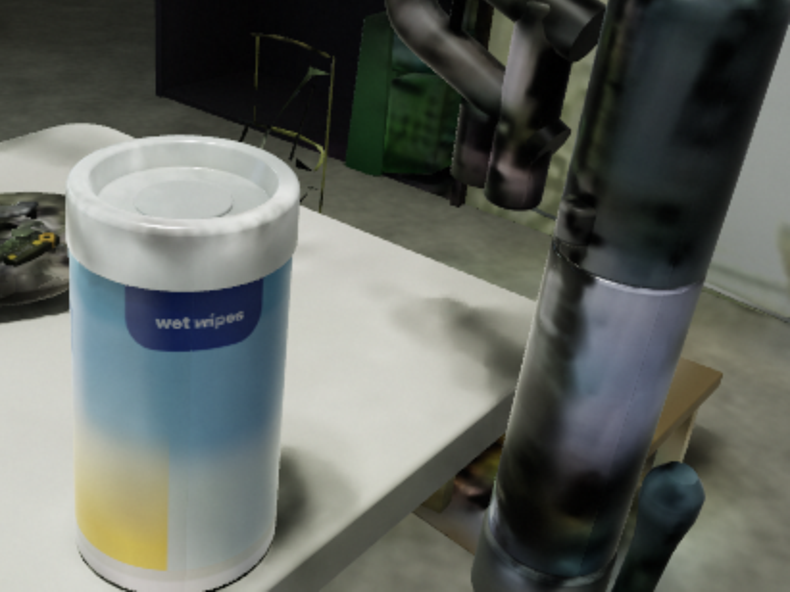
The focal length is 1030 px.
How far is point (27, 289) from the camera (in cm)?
73.7
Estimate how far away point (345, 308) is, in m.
0.796
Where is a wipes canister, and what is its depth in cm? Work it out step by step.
Position in the image: (158, 498)
Endpoints: (73, 421), (282, 426)
Size in the image = sqrt((282 - 73)^2 + (426 - 421)^2) = 209 px
Physical size ≈ 10.3 cm
Depth = focal length * physical size / size in the image = 1030 * 10.3 / 209 = 50.8 cm
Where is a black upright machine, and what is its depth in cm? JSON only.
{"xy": [566, 421], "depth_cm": 57.0}
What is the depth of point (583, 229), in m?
0.516
